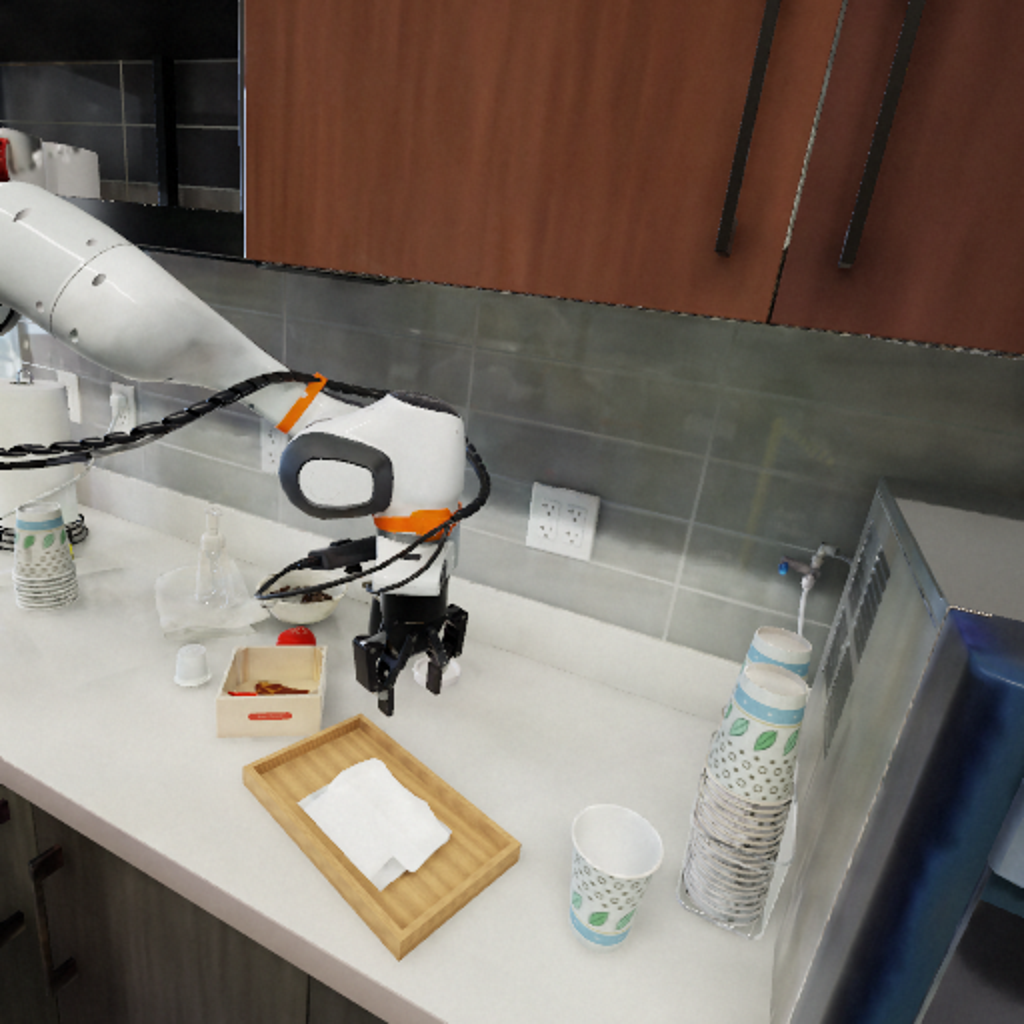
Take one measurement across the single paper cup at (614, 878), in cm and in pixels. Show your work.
Real size ~ 7.4 cm
Edges: (572, 877), (649, 880)
Apparent size = sqrt((649 - 572)**2 + (880 - 877)**2) = 77 px
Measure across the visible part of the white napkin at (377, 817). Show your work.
Real size ~ 10.2 cm
Edges: (342, 850), (407, 790)
Apparent size = sqrt((407 - 342)**2 + (850 - 790)**2) = 88 px
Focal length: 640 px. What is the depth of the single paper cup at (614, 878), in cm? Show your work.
Depth = focal length * real size / apparent size = 640 * 7.4 / 77 = 61.5 cm
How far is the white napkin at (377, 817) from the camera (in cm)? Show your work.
Depth = focal length * real size / apparent size = 640 * 10.2 / 88 = 74.2 cm
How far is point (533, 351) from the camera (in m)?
1.008
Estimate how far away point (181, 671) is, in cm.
92.7
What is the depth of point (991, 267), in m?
0.484
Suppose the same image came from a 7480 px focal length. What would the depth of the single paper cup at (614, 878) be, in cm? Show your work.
Depth = focal length * real size / apparent size = 7480 * 7.4 / 77 = 718.9 cm
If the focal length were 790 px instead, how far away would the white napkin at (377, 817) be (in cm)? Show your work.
Depth = focal length * real size / apparent size = 790 * 10.2 / 88 = 91.6 cm
